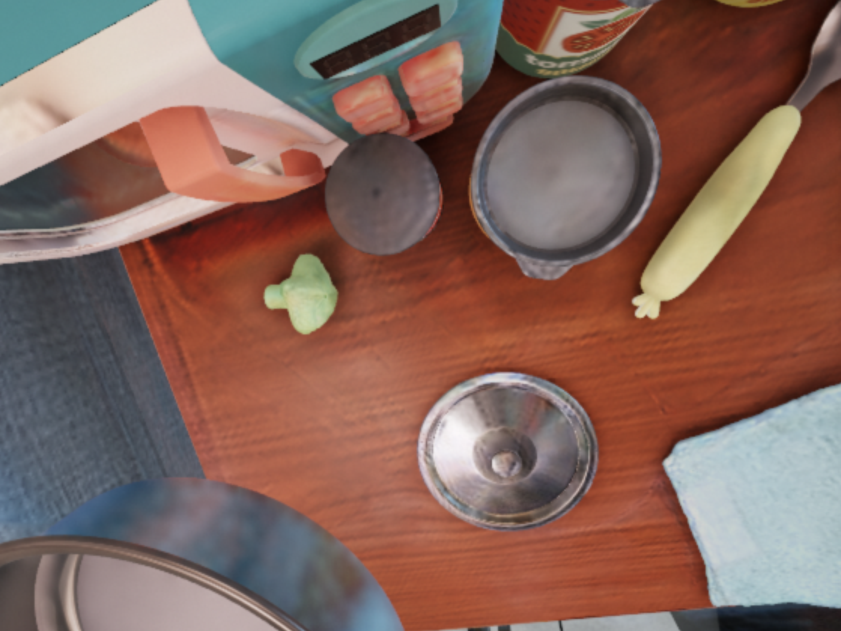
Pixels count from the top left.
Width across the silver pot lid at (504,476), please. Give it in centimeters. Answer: 9.9 cm
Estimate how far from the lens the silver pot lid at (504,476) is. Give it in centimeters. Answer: 25.3 cm
